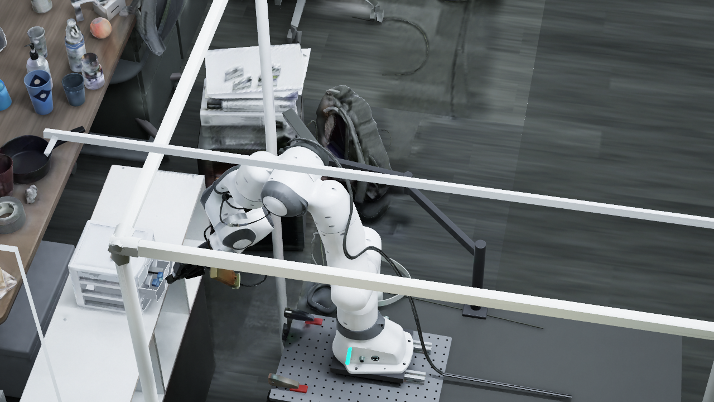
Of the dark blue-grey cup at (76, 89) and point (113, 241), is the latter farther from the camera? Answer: No.
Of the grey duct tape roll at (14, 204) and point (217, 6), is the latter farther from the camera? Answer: No.
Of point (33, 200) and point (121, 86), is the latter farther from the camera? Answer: Yes.
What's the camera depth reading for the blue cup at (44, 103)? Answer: About 476cm.
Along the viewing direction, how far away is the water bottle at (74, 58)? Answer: About 489cm.
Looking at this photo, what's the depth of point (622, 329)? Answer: About 416cm.
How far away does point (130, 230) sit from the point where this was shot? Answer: About 296cm.
